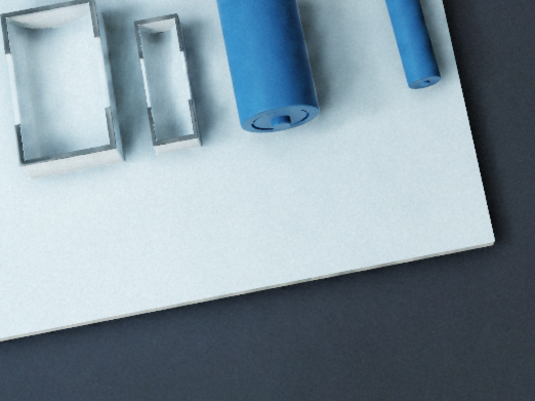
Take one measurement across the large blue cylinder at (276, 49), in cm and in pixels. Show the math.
Physical size: about 3.2 cm
Edges: (227, 59), (305, 44)
Size in the image = sqrt((305 - 227)^2 + (59 - 44)^2) = 79 px
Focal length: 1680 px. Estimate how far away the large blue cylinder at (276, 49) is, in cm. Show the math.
Depth = focal length * physical size / size in the image = 1680 * 3.2 / 79 = 68.1 cm
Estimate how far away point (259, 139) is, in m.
0.69
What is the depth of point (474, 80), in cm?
70.4
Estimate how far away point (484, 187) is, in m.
0.69
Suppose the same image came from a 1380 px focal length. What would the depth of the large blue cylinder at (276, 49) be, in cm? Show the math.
Depth = focal length * physical size / size in the image = 1380 * 3.2 / 79 = 55.9 cm
